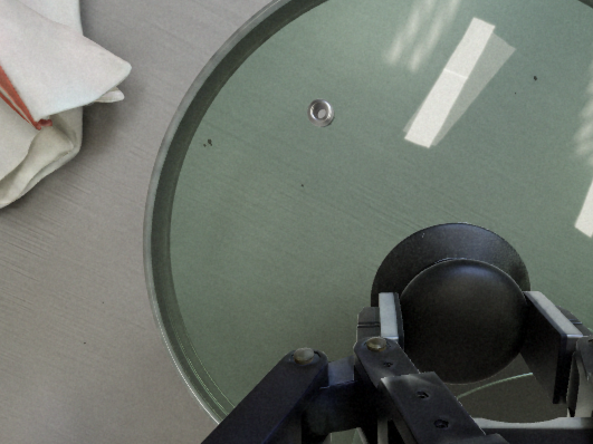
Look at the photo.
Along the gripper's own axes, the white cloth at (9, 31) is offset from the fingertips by twenty-two centimetres to the left, eleven centimetres up and eleven centimetres forward.
